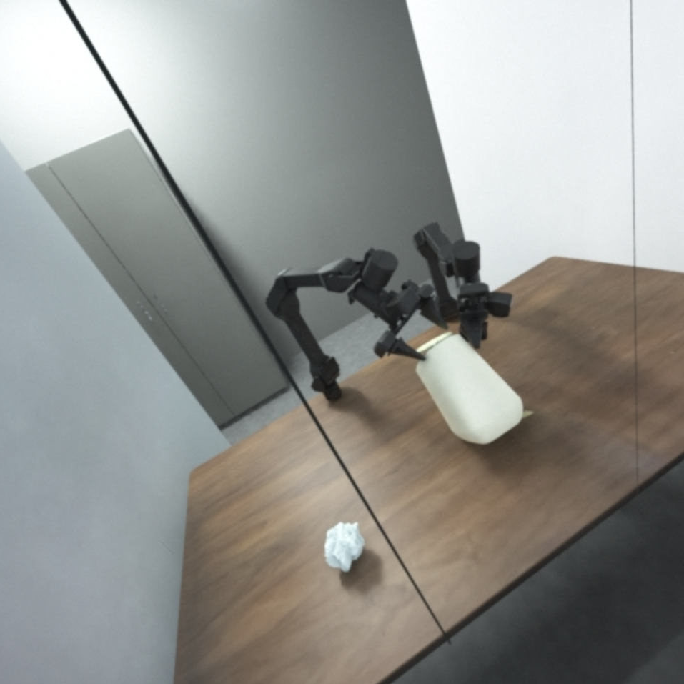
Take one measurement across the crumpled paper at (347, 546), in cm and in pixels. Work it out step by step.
True span ≈ 6.7 cm
Opposite edges: (325, 545), (362, 548)
Span in pixels = √((362 - 325)² + (548 - 545)²) = 37 px
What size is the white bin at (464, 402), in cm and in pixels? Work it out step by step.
True span ≈ 22.9 cm
Opposite edges: (423, 345), (503, 433)
Span in pixels = √((503 - 423)² + (433 - 345)²) = 119 px
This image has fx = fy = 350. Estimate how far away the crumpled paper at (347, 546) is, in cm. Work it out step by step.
Depth = focal length · true span / span in pixels = 350 · 6.7 / 37 = 63.4 cm
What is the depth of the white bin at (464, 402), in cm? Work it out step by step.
Depth = focal length · true span / span in pixels = 350 · 22.9 / 119 = 67.4 cm
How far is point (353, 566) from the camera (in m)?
0.64
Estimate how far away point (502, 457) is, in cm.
70.1
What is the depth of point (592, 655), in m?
0.94
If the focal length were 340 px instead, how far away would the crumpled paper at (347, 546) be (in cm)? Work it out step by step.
Depth = focal length · true span / span in pixels = 340 · 6.7 / 37 = 61.6 cm
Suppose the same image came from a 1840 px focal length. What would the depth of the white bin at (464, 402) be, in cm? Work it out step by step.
Depth = focal length · true span / span in pixels = 1840 · 22.9 / 119 = 354.1 cm
